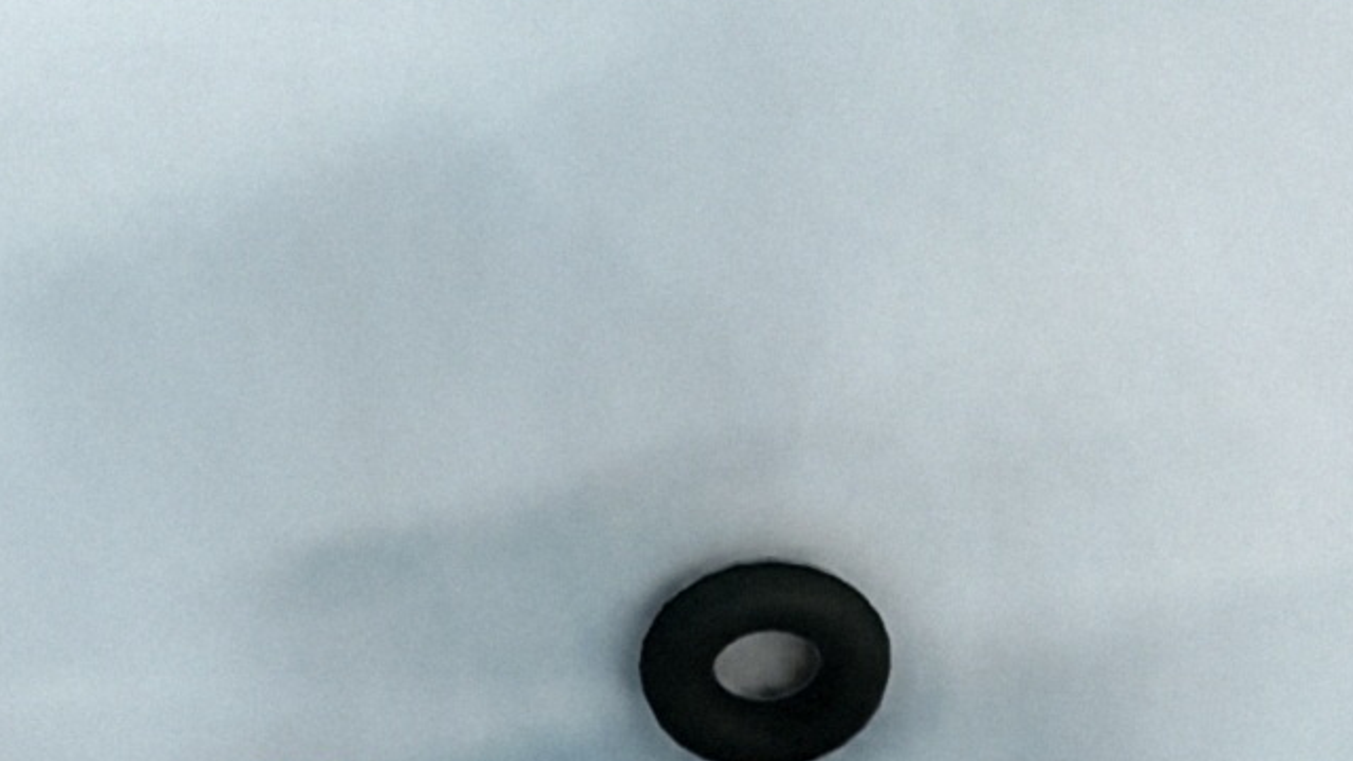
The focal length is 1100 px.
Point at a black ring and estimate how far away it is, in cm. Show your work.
Pixel: (859, 666)
Endpoints: (638, 663), (891, 663)
Apparent span = 891 - 638 = 253 px
Physical span ≈ 2.5 cm
Distance = focal length * physical span / apparent span = 1100 * 2.5 / 253 = 10.9 cm
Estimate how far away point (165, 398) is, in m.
0.101
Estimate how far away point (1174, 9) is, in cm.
8.6
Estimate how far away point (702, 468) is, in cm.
10.4
